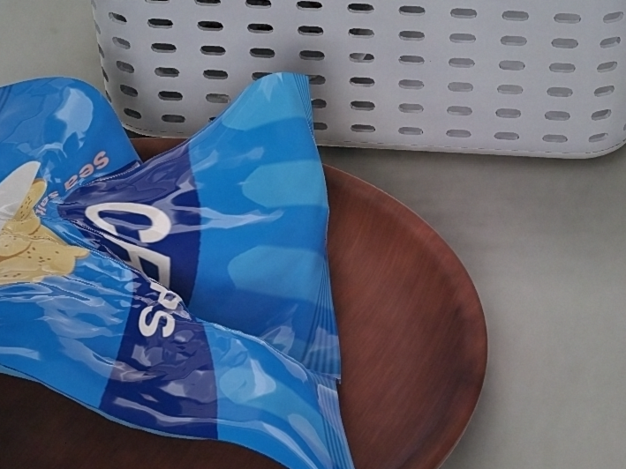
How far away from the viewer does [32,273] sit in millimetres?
569

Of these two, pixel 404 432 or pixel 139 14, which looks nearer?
pixel 404 432

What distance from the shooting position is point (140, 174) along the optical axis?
0.604 m

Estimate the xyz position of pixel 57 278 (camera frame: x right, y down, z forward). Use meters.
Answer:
(-0.054, 0.009, 0.568)

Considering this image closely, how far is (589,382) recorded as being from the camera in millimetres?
601

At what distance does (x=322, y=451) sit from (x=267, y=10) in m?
0.148

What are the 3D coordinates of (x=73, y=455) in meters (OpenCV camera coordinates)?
(-0.050, 0.046, 0.569)

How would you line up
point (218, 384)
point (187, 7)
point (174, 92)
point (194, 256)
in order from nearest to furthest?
point (218, 384) → point (194, 256) → point (187, 7) → point (174, 92)

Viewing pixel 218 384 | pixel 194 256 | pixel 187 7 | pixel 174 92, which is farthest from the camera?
pixel 174 92

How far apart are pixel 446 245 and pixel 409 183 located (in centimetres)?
5.5

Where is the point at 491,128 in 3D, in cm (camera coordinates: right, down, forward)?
(4.4, -2.6, 66.2)

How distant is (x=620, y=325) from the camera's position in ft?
2.024

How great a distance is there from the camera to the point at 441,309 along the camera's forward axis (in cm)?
59.7

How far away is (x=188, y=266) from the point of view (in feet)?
1.932

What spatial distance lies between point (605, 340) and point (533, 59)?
7.5cm

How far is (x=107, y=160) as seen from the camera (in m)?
0.612

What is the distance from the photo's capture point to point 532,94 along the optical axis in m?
0.654

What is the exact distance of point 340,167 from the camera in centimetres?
66.8

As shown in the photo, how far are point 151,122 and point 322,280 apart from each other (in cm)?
9.4

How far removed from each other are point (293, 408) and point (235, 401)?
12 mm

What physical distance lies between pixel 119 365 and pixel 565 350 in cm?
11.3

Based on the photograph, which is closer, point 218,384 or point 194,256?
point 218,384
